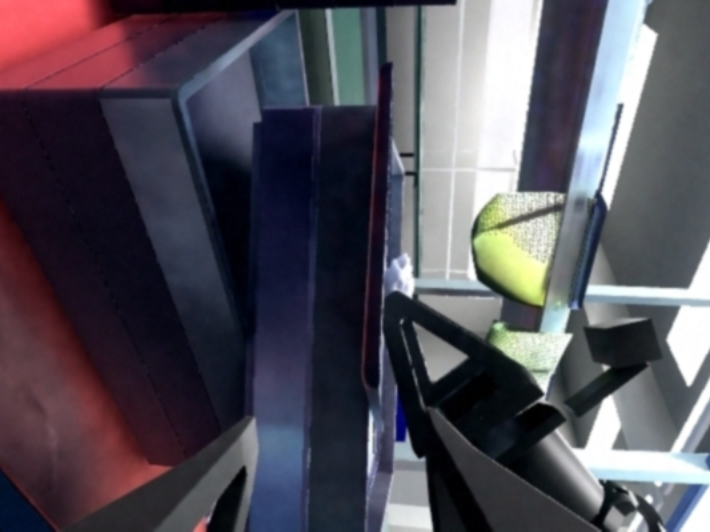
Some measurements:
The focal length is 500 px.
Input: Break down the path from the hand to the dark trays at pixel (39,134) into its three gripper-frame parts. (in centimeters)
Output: You'd move 14.7 cm to the left, 7.5 cm up and 11.7 cm forward.
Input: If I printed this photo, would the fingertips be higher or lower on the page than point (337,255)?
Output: In the photo, the fingertips appear lower than point (337,255).
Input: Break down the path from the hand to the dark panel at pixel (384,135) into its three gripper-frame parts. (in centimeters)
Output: You'd move 1.6 cm to the right, 7.7 cm up and 10.2 cm forward.
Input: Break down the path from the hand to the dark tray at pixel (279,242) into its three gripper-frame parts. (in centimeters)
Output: You'd move 4.4 cm to the left, 0.9 cm up and 15.3 cm forward.
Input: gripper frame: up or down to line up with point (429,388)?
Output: For pointing at point (429,388), the required vertical shift in gripper coordinates is down.
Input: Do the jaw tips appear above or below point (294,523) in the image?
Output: The jaw tips appear above point (294,523) in the image.
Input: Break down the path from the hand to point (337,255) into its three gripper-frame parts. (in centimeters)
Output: You'd move 0.9 cm to the left, 0.3 cm up and 14.6 cm forward.
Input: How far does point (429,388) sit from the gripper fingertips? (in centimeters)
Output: Around 19.8 cm, I'd say.
